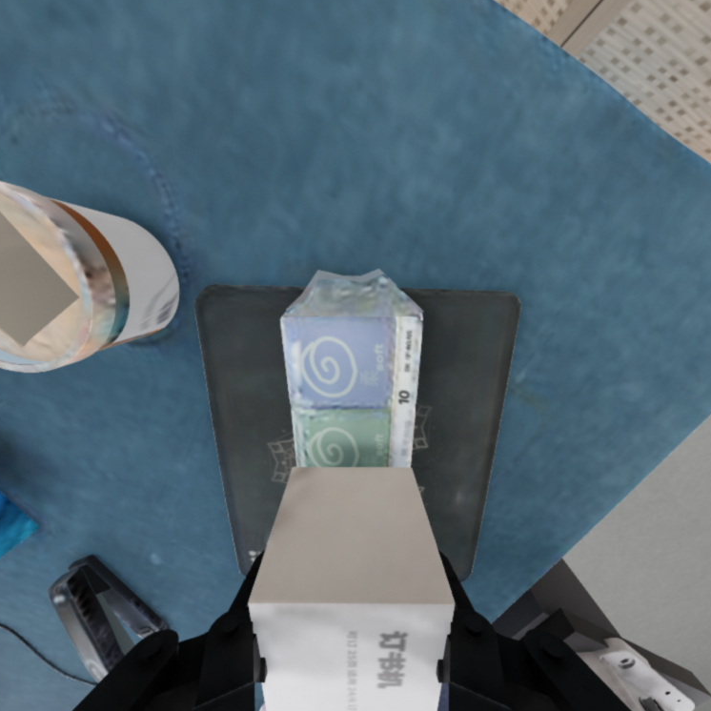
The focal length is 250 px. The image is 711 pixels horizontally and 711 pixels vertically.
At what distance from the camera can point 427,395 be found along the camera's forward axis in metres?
0.19

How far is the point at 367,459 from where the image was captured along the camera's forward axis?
15.4 centimetres

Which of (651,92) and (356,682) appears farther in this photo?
(651,92)

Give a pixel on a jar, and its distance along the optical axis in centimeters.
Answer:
[139,298], 13.7 centimeters

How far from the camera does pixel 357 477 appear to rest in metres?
0.12

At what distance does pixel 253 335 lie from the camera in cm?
17.7

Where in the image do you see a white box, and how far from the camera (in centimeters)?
[352, 597], 7.3 centimeters

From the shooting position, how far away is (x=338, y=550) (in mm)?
86

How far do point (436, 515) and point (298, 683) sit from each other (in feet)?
0.56

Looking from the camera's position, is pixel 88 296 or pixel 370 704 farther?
pixel 88 296

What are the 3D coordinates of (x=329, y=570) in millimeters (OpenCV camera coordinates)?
(-8, 68, 80)

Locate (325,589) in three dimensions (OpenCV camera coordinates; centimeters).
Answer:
(-0.9, 6.9, 7.5)

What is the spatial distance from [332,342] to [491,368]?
0.12 meters

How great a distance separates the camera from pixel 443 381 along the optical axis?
187 millimetres

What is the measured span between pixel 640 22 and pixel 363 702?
2.510 ft

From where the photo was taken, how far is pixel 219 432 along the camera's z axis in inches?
7.88

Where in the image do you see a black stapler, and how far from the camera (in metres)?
(86, 586), 0.229 metres

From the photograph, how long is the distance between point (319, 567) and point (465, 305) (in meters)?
0.16

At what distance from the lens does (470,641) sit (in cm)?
6.9

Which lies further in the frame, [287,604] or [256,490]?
[256,490]
